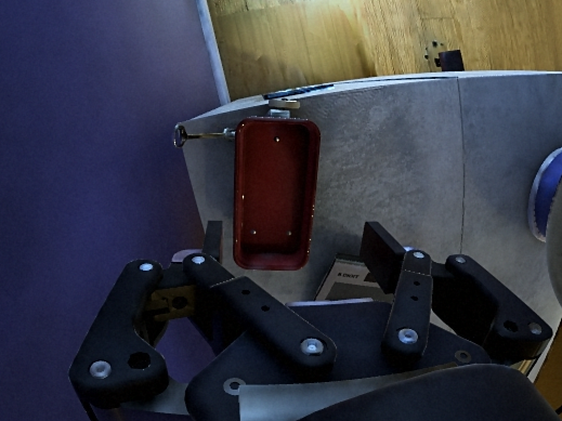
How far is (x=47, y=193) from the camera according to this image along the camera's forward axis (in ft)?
0.39

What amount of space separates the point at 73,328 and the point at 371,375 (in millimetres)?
123

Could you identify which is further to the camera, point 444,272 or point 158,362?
point 444,272

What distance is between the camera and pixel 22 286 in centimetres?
9.2

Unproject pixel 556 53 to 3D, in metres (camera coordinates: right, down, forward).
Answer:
(1.173, -0.630, 0.904)

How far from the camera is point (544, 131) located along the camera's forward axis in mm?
239

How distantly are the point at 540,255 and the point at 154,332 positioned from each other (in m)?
0.39

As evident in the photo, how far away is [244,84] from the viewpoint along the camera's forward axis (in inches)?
35.73

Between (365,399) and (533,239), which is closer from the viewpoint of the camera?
(365,399)

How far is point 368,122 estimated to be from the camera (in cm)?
22.8

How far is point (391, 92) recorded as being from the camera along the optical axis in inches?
8.68

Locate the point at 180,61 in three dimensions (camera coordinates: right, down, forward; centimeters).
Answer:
(-15.1, -22.6, 43.8)

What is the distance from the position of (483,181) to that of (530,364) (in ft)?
0.70

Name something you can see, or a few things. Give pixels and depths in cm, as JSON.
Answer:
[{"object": "red wagon", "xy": [276, 155], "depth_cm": 20.5}]

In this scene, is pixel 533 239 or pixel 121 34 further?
pixel 533 239

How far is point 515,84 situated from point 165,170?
13.26 inches

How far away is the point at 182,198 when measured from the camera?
1.089ft

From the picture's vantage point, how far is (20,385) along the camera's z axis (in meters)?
0.07
